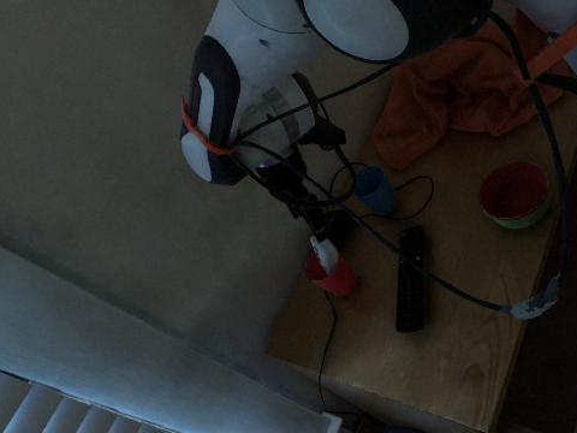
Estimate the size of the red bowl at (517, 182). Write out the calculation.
Real size: about 11.8 cm
Edges: (482, 207), (545, 175)
Size in the image = sqrt((545 - 482)^2 + (207 - 175)^2) = 71 px
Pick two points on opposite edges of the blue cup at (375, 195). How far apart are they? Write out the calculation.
Real size: about 10.4 cm
Edges: (360, 170), (386, 214)
Size in the image = sqrt((386 - 360)^2 + (214 - 170)^2) = 51 px
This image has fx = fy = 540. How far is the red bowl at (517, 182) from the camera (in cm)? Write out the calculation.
Depth = focal length * real size / size in the image = 540 * 11.8 / 71 = 89.7 cm
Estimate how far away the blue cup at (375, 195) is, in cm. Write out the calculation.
Depth = focal length * real size / size in the image = 540 * 10.4 / 51 = 110.1 cm
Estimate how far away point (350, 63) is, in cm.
123.8
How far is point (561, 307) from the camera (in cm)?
104.6
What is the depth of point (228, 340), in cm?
102.2
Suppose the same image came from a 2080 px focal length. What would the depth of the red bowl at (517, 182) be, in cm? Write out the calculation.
Depth = focal length * real size / size in the image = 2080 * 11.8 / 71 = 345.7 cm
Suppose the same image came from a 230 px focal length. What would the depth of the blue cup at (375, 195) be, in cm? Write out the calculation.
Depth = focal length * real size / size in the image = 230 * 10.4 / 51 = 46.9 cm
